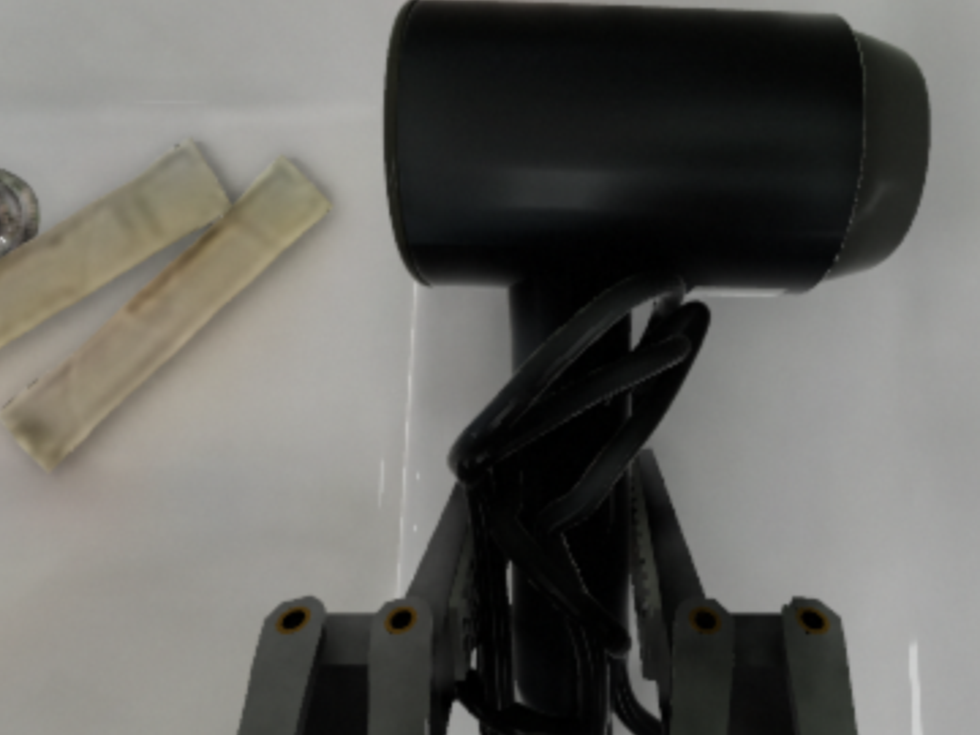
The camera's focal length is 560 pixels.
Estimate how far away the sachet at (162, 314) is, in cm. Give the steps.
Real span: about 21.1 cm
Endpoints: (19, 445), (310, 181)
Apparent span = sqrt((310 - 19)^2 + (445 - 181)^2) = 393 px
Distance = focal length * real span / apparent span = 560 * 21.1 / 393 = 30.1 cm
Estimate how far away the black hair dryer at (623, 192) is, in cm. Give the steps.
Real span: about 11.6 cm
Endpoints: (386, 184), (919, 204)
Apparent span = sqrt((919 - 386)^2 + (204 - 184)^2) = 533 px
Distance = focal length * real span / apparent span = 560 * 11.6 / 533 = 12.2 cm
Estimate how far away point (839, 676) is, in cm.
9.6
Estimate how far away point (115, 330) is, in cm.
31.2
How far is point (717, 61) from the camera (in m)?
0.118
